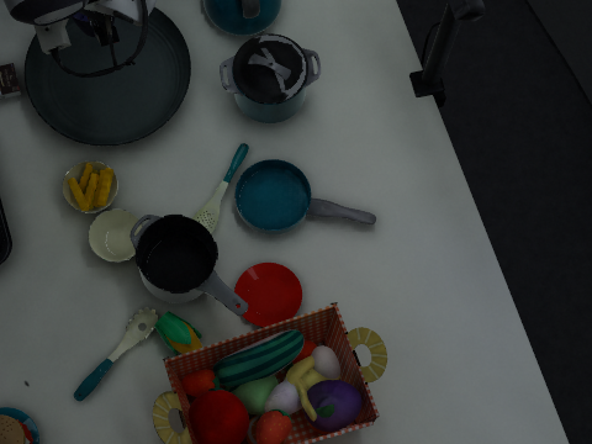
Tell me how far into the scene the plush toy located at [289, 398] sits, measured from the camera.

277 cm.

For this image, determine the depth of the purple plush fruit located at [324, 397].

274 cm.

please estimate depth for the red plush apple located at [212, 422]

272 cm.

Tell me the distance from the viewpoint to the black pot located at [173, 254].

289 cm.

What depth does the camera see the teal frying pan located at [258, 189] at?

294 cm.

